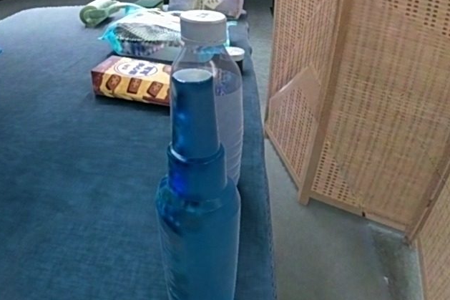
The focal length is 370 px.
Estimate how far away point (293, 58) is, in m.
1.412
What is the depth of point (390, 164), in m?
1.106
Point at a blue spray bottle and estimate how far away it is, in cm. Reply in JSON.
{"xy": [206, 288], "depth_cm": 17.2}
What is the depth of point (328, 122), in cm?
119.9
